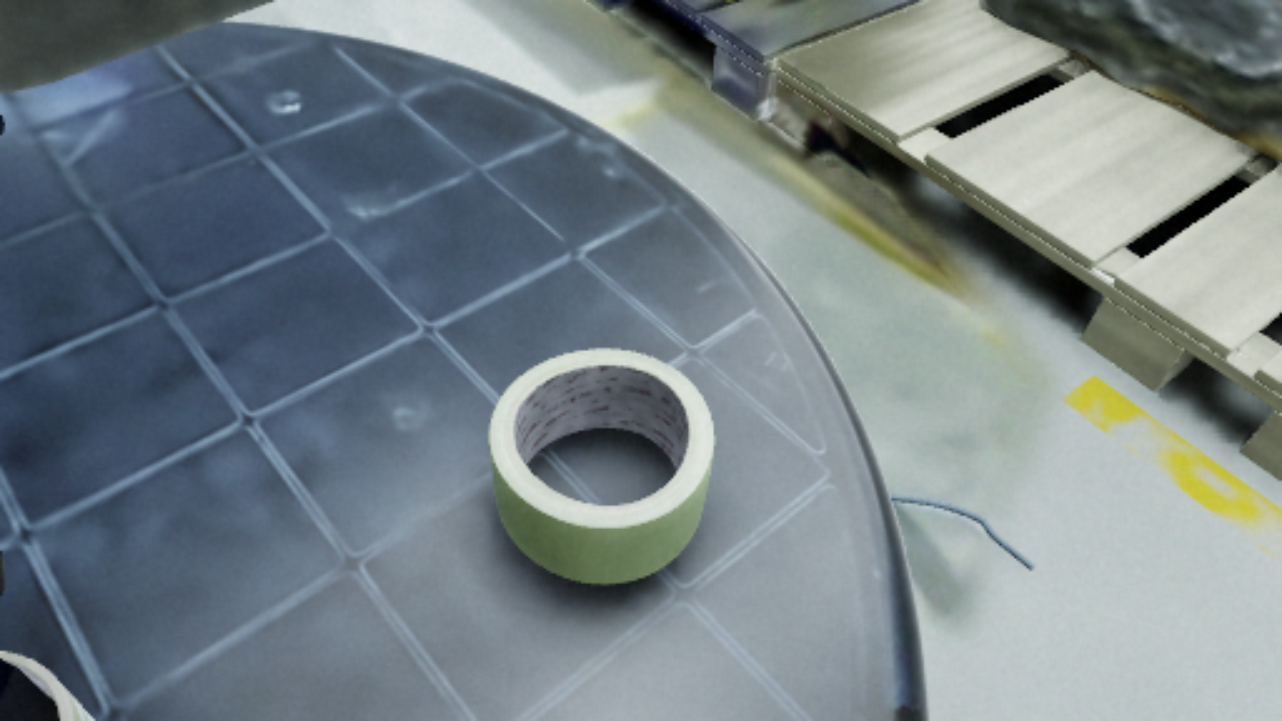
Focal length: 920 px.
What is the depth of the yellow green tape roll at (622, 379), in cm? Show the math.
Physical size ≈ 10.5 cm
Edge pixels: (600, 350), (600, 583)
Apparent size = 583 - 350 = 233 px
Distance = focal length · physical size / apparent size = 920 · 10.5 / 233 = 41.5 cm
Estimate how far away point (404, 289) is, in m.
0.518
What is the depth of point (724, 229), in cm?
57.1
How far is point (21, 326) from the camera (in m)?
0.484
